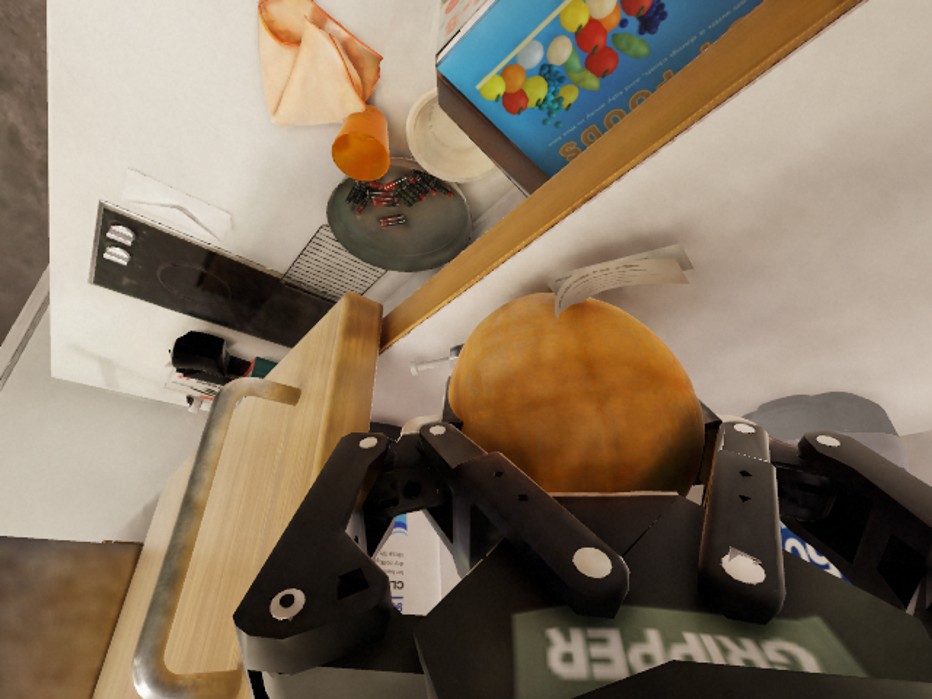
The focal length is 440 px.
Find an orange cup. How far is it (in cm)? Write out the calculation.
Position in the image: (361, 137)
Edges: (333, 142), (388, 142)
Size in pixels = 388 - 333 = 55 px
Real size ~ 8.0 cm
Depth = focal length * real size / size in pixels = 440 * 8.0 / 55 = 64.0 cm
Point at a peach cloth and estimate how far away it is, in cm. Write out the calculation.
Position in the image: (338, 79)
Edges: (259, 63), (380, 63)
Size in pixels = 380 - 259 = 121 px
Real size ~ 15.6 cm
Depth = focal length * real size / size in pixels = 440 * 15.6 / 121 = 56.7 cm
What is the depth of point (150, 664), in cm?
13.1
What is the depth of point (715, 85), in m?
0.098
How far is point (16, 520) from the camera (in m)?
1.296
